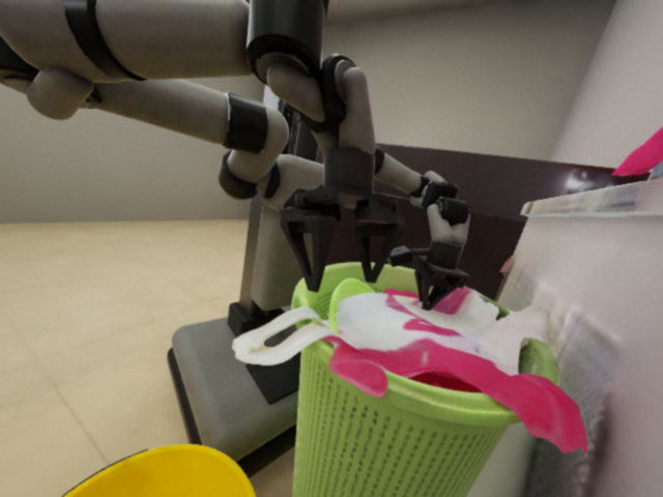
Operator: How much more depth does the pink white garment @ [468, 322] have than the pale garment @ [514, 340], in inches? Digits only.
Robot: 4
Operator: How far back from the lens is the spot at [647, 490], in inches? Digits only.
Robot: 7
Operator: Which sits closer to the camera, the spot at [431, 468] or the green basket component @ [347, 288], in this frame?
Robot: spot at [431, 468]
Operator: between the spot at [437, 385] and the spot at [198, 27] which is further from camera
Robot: spot at [437, 385]
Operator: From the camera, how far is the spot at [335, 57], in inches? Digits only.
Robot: 8
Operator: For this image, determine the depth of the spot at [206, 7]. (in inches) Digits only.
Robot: 7
